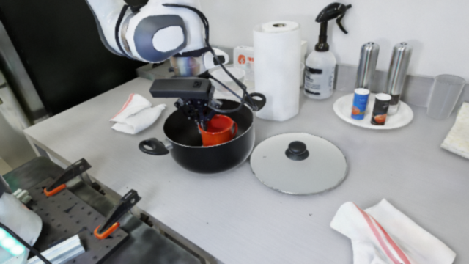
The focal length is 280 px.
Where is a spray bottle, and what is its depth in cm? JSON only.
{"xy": [321, 77], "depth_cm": 96.8}
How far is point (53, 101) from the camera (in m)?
1.142
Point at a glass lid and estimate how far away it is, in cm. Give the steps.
Pixel: (296, 152)
Opposite edges: (249, 163), (347, 163)
Span in pixels = 347 - 249 = 98 px
Physical span ≈ 24.4 cm
Depth = focal length × physical span / span in pixels = 280 × 24.4 / 98 = 69.7 cm
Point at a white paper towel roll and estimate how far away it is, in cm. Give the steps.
Pixel: (286, 51)
Opposite edges: (277, 20), (277, 121)
Span in pixels = 121 - 20 = 101 px
Physical span ≈ 30.5 cm
Depth = focal length × physical span / span in pixels = 280 × 30.5 / 101 = 84.6 cm
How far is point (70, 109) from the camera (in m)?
1.122
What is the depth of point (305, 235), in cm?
56.5
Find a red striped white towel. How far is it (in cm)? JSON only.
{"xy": [131, 121], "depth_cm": 93.8}
